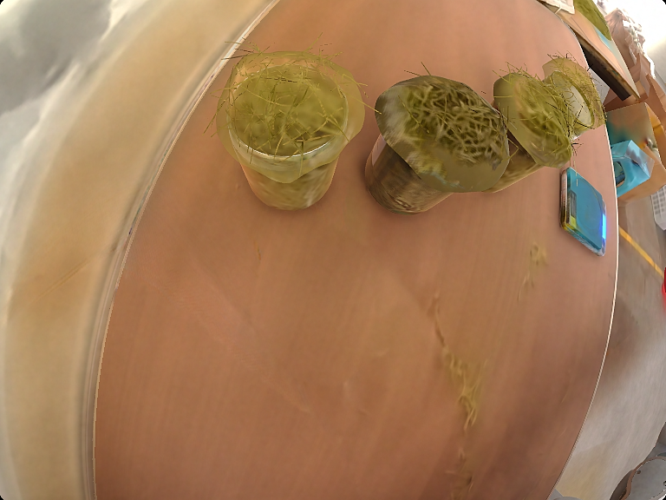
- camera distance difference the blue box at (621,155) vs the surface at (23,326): 22in
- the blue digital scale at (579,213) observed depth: 12in
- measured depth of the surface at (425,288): 11in
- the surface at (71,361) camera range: 8in
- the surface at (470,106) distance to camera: 6in
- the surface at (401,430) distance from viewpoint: 10in
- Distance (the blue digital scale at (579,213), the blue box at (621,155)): 39in
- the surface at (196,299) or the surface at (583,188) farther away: the surface at (583,188)
